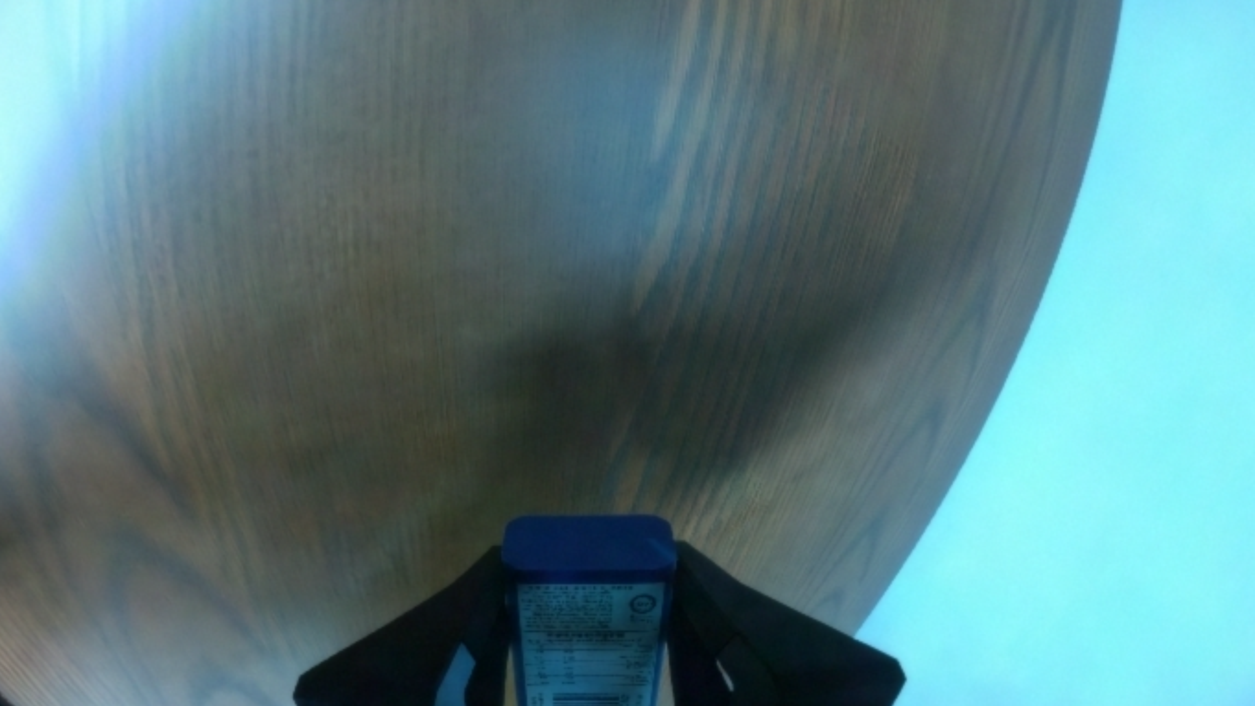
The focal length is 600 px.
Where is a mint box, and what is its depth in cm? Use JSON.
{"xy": [616, 635], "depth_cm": 13.4}
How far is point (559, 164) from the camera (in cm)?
18.2
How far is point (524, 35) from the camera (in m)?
0.153
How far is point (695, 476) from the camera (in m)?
0.299
